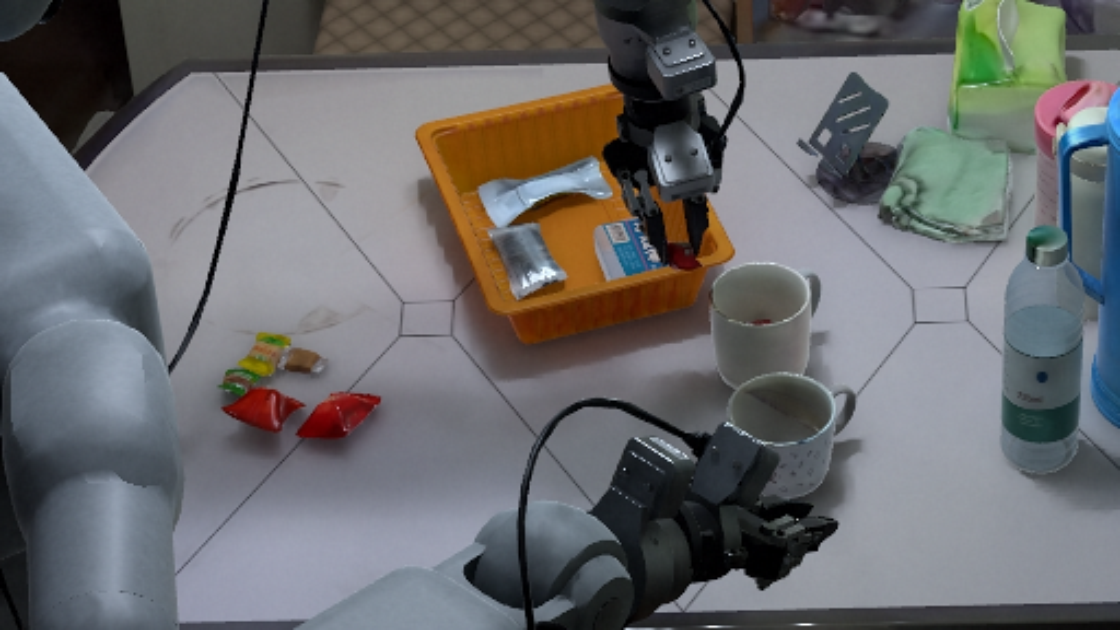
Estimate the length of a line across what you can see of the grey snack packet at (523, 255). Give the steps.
Actual span: about 4.0 cm
Opposite edges: (503, 264), (546, 245)
Apparent span = sqrt((546 - 503)^2 + (264 - 245)^2) = 47 px
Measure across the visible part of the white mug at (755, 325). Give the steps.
Actual span: about 7.8 cm
Opposite edges: (711, 325), (811, 325)
Apparent span = 811 - 711 = 100 px
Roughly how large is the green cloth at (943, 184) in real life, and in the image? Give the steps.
Actual span: about 9.9 cm
Opposite edges: (893, 175), (1010, 198)
Apparent span = sqrt((1010 - 893)^2 + (198 - 175)^2) = 119 px
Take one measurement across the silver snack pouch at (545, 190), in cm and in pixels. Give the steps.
Actual span: about 10.3 cm
Opposite edges: (483, 207), (601, 175)
Apparent span = sqrt((601 - 483)^2 + (207 - 175)^2) = 122 px
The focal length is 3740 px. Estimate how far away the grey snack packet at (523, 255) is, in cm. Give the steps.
Distance = focal length * actual span / apparent span = 3740 * 4.0 / 47 = 318.3 cm
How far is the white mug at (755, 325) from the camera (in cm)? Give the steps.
Distance = focal length * actual span / apparent span = 3740 * 7.8 / 100 = 291.7 cm
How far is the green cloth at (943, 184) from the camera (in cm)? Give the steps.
Distance = focal length * actual span / apparent span = 3740 * 9.9 / 119 = 311.1 cm
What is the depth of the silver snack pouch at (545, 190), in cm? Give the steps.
Distance = focal length * actual span / apparent span = 3740 * 10.3 / 122 = 315.8 cm
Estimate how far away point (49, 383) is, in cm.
228.2
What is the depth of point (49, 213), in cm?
239.9
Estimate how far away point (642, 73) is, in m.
2.751
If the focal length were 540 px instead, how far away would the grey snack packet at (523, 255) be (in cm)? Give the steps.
Distance = focal length * actual span / apparent span = 540 * 4.0 / 47 = 46.0 cm
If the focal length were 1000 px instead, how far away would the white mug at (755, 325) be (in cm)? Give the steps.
Distance = focal length * actual span / apparent span = 1000 * 7.8 / 100 = 78.0 cm
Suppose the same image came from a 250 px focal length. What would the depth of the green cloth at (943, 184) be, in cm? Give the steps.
Distance = focal length * actual span / apparent span = 250 * 9.9 / 119 = 20.8 cm
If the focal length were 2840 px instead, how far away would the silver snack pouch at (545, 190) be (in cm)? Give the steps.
Distance = focal length * actual span / apparent span = 2840 * 10.3 / 122 = 239.8 cm
